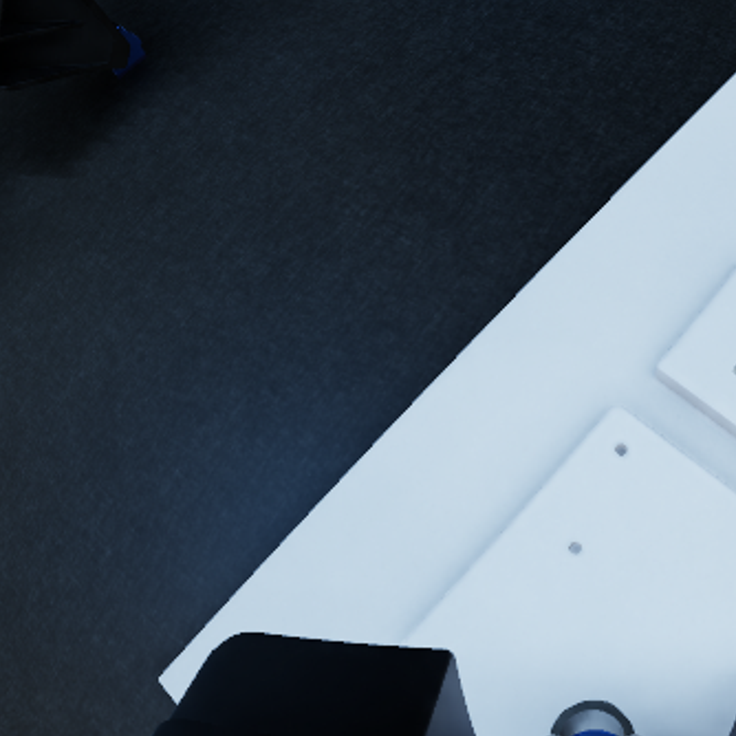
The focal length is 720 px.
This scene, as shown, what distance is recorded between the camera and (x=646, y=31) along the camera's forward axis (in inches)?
10.37

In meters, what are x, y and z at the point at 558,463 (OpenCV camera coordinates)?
(0.054, 0.028, 0.199)

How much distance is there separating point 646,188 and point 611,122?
0.131 feet

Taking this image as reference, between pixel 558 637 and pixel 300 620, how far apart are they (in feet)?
0.247

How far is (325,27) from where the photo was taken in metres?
0.314

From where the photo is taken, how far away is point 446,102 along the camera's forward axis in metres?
0.274

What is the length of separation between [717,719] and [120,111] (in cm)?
35.0

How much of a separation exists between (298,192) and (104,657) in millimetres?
184

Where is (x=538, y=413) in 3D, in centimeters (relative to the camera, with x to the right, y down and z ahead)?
(5.0, 1.3, 20.6)

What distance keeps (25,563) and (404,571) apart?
0.489 feet

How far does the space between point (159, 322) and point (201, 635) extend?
0.117 metres

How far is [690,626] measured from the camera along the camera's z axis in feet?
0.535

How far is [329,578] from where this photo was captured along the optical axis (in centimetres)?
20.6

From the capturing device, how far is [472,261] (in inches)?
9.49

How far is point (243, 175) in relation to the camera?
0.287 m

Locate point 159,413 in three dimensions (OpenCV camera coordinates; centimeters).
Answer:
(-7.6, 1.6, 25.3)

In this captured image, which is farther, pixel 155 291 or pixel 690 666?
pixel 155 291

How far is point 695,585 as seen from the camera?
0.167 m

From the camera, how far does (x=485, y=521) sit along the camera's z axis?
7.83 inches
